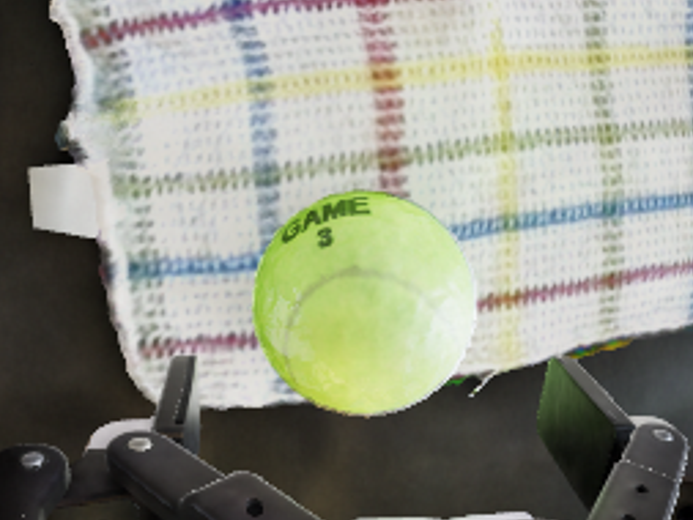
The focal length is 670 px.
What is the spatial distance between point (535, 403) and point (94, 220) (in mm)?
189

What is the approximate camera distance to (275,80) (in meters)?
0.216

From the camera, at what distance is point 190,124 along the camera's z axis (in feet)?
0.709

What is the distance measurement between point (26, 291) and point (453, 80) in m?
0.170

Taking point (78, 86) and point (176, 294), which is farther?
point (176, 294)

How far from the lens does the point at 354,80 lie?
0.723ft

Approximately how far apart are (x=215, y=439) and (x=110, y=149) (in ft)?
0.394

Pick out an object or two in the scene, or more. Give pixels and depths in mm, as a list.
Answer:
- tennis ball (351, 324): 174 mm

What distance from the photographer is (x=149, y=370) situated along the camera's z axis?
0.781 ft

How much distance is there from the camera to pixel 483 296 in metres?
0.251

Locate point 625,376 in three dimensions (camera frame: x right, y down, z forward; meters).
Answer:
(0.123, 0.047, 0.274)

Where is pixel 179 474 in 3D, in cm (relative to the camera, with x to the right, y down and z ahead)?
(-2.6, 3.4, 9.9)

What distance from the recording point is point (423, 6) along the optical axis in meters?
0.215

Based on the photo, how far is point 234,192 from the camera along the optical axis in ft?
0.741

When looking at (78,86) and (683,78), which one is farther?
(683,78)

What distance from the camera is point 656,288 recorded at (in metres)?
0.262

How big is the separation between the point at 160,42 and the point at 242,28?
0.027 metres
